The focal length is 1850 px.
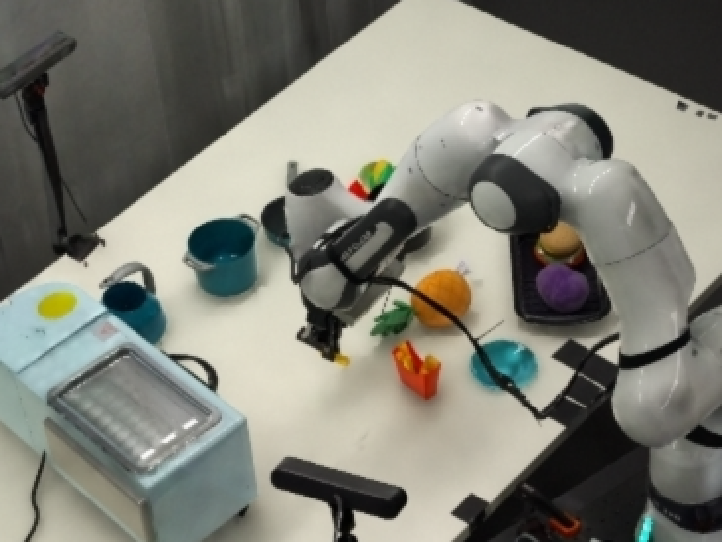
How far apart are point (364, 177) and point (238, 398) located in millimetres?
530

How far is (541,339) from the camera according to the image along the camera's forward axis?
2953mm

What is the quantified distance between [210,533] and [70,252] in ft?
2.31

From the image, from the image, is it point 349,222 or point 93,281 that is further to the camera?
point 93,281

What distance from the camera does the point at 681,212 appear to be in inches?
123.79

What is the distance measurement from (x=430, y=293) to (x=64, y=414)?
0.64 metres

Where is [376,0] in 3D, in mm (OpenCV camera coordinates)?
(35, -595, 4082)

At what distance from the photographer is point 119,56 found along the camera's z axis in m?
3.32

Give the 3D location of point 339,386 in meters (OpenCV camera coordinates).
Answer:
(-0.034, 0.182, 2.909)

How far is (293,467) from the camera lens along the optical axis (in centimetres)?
226.2

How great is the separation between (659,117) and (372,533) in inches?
41.38

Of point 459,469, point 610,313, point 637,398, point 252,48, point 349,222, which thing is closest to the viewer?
point 637,398

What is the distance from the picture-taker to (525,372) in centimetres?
289.8

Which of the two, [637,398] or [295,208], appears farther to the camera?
[295,208]

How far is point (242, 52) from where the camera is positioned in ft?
11.76

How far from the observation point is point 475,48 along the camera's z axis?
351.9cm

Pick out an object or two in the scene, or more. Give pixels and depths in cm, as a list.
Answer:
- teal pot (214, 252): 313.5 cm
- light blue toaster oven (8, 370): 270.4 cm
- purple plush eggplant (560, 279): 295.9 cm

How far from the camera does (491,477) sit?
2753 millimetres
